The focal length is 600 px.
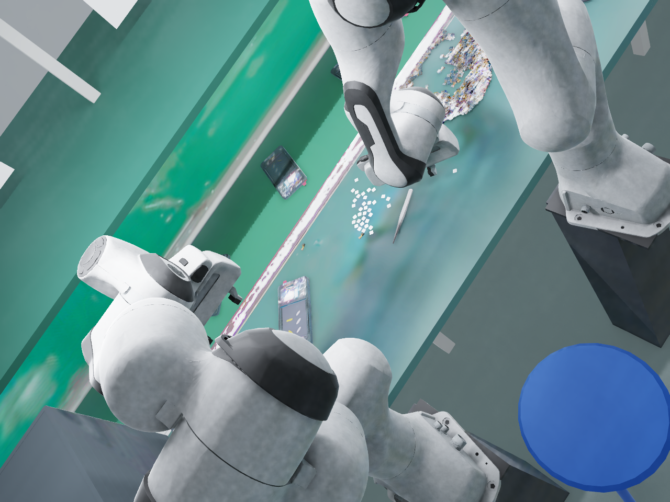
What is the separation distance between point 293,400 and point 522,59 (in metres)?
0.555

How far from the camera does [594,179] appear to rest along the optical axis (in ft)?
3.331

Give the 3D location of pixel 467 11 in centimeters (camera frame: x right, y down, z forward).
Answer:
(16.4, -29.7, 73.9)

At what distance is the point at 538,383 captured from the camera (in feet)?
4.349

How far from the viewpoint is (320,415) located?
0.505 m

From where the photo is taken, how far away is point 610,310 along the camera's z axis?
161.6 centimetres

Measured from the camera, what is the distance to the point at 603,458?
3.929 ft

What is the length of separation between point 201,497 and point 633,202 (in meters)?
0.857

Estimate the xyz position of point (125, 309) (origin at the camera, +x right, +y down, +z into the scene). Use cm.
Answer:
(-22.1, 6.2, 62.9)

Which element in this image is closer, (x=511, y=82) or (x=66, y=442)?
(x=511, y=82)

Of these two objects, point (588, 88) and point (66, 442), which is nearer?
point (588, 88)

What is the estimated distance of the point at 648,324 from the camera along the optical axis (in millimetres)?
1516

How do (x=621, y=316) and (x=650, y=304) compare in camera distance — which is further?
(x=621, y=316)

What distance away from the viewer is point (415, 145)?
1.033 meters

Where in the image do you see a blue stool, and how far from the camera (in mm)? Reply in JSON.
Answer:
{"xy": [612, 424], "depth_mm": 1214}

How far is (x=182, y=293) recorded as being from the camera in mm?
843

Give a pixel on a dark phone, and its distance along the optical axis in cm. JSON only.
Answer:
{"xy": [281, 163], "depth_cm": 167.1}

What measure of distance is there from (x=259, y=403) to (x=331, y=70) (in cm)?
139.8

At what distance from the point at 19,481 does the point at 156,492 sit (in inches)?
33.07
